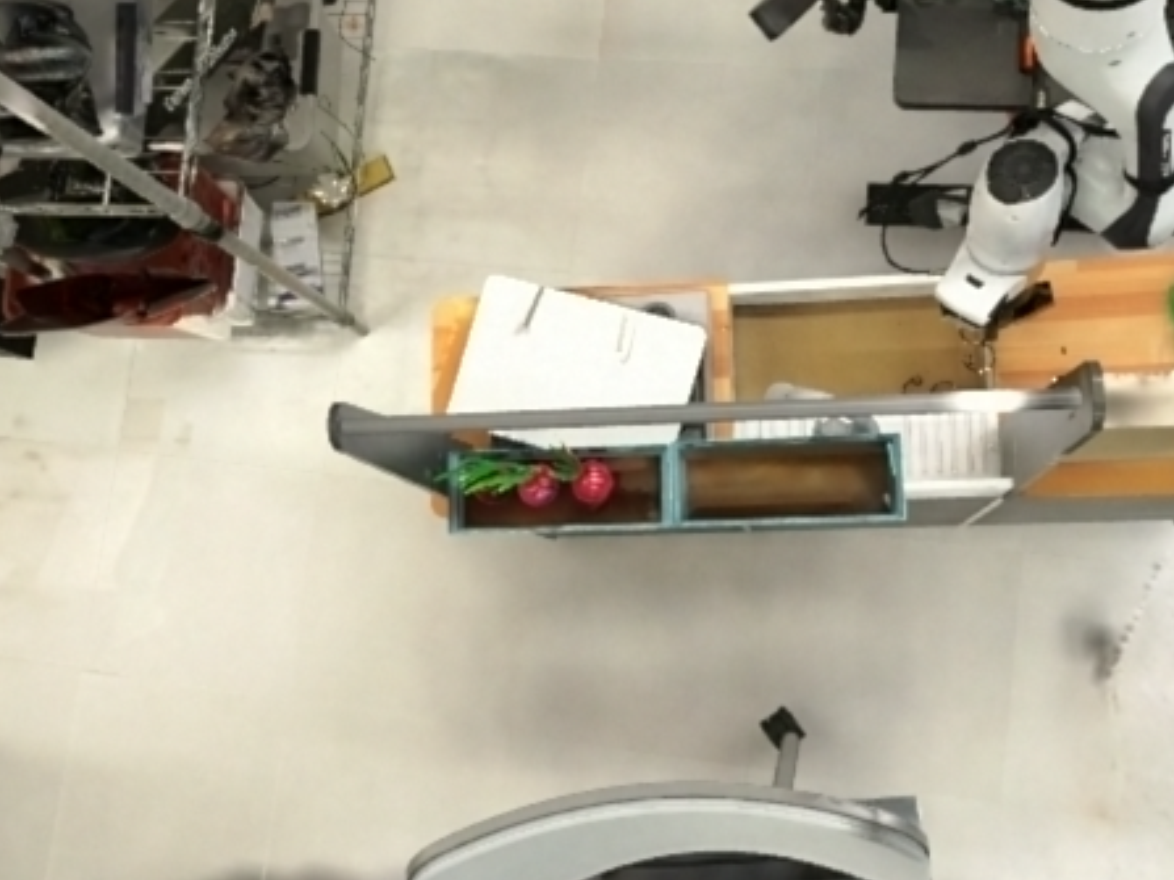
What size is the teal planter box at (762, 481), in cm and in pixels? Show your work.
Real span ≈ 26.2 cm
Edge pixels: (670, 485), (903, 476)
Span in the image = sqrt((903 - 670)^2 + (485 - 476)^2) = 233 px
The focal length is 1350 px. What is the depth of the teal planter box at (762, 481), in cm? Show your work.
Depth = focal length * real span / span in the image = 1350 * 26.2 / 233 = 151.8 cm
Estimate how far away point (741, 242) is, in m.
2.34
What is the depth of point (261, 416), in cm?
244.9
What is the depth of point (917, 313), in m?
1.78
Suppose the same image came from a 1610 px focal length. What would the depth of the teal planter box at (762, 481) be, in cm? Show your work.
Depth = focal length * real span / span in the image = 1610 * 26.2 / 233 = 181.0 cm
